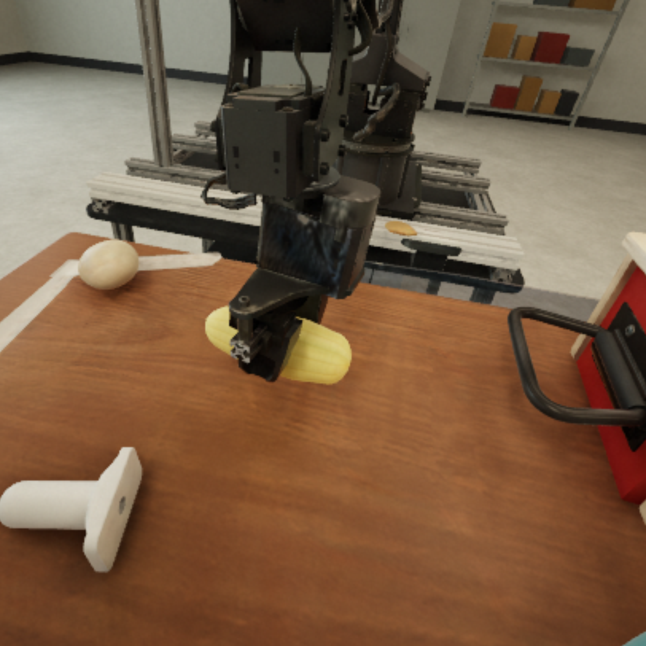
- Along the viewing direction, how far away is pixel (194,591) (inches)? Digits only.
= 7.1
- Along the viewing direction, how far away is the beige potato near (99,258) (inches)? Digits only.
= 12.1
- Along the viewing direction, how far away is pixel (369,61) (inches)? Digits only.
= 15.6
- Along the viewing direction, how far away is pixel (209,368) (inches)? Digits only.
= 10.9
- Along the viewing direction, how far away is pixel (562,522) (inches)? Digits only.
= 9.0
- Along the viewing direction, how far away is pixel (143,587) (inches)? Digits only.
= 7.0
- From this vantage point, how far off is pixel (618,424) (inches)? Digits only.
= 9.0
